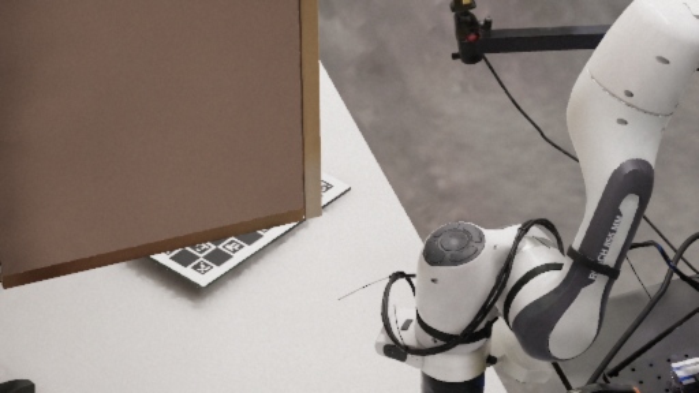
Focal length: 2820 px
In camera coordinates, the surface at (690, 370) has a depth of 3.6 meters.
In camera coordinates, the surface at (347, 258) has a depth of 3.7 meters.
In camera coordinates, the brown rectangular panel at pixel (310, 126) has a depth of 2.9 meters.
